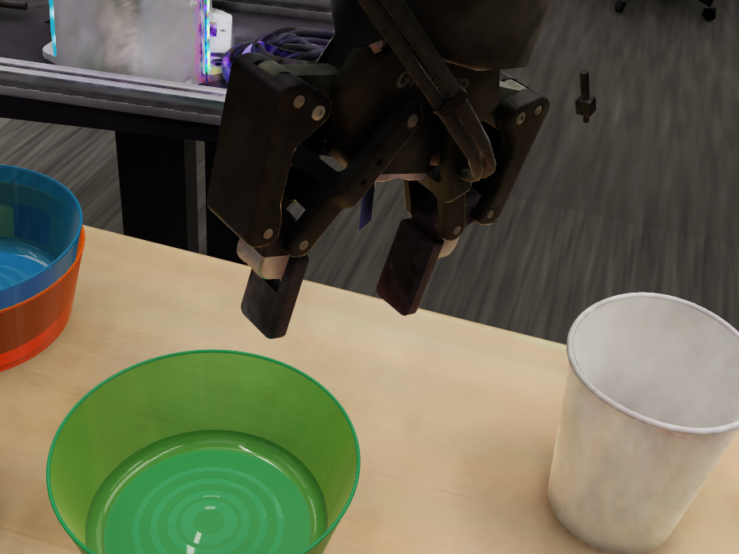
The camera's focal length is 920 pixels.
Please tell me the depth of the green bowl @ (207, 466) as seen from the camera. I need it in mm. Looks like 406 millimeters.
If you measured from the camera, would the orange bowl @ (13, 335) or the point at (330, 108) be closer? The point at (330, 108) is nearer the lens.
Between the point at (14, 372) and the point at (311, 166), which is nearer the lens? The point at (311, 166), by the look of it.
Compare the depth of the point at (198, 290) and the white cup @ (667, 428); which is closer to the camera? The white cup @ (667, 428), it seems.
Which is nearer to us in this shot, the point at (324, 221) or the point at (430, 233)? It's the point at (324, 221).
Report the depth value at the point at (46, 531). I need it in mm. Depth: 376 millimeters.
